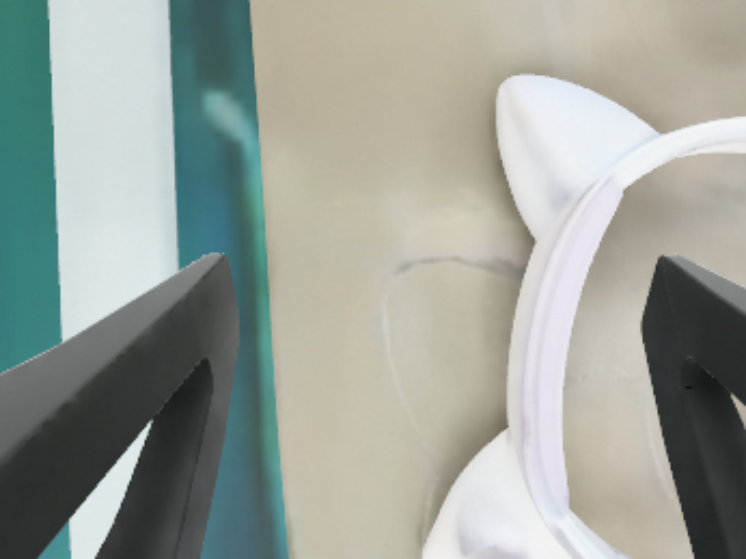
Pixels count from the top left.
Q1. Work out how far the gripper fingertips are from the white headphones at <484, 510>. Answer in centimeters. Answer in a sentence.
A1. I estimate 14.4 centimeters.

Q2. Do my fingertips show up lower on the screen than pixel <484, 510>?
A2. No.

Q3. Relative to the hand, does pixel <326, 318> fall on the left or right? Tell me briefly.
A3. Should be left.

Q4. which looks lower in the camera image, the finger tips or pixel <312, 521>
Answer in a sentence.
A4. Pixel <312, 521> is lower in the camera image.

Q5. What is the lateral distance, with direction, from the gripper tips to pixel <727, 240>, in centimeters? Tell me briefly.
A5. Roughly 11.6 centimeters to the right for pixel <727, 240>.

